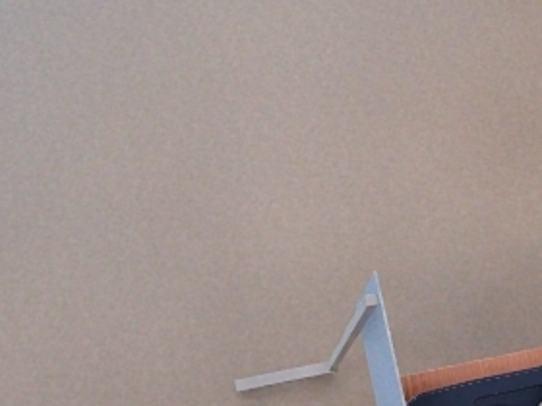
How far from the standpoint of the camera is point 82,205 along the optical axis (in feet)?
7.98

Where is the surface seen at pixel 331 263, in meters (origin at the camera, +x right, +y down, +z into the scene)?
(0.162, 0.161, 2.392)

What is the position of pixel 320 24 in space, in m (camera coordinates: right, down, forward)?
(0.143, -0.510, 2.600)

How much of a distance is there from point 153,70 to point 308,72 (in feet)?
1.40

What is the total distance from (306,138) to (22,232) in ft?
2.58

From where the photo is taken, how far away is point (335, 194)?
8.035ft

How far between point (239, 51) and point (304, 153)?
35.2 cm

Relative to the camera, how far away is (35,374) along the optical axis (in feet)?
7.56

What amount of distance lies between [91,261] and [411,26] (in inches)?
43.66

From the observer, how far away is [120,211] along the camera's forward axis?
95.66 inches

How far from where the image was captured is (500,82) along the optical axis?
2554mm

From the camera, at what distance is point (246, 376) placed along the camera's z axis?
2.30 m

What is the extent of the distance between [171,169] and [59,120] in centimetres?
32.8

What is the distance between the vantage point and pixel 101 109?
2515 mm

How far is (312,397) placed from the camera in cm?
228.8

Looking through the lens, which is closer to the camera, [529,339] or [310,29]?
[529,339]

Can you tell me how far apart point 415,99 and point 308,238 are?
50.8 cm

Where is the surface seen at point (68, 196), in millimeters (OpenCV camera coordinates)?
(-526, -16, 2441)

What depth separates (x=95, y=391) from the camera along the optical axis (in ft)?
7.52
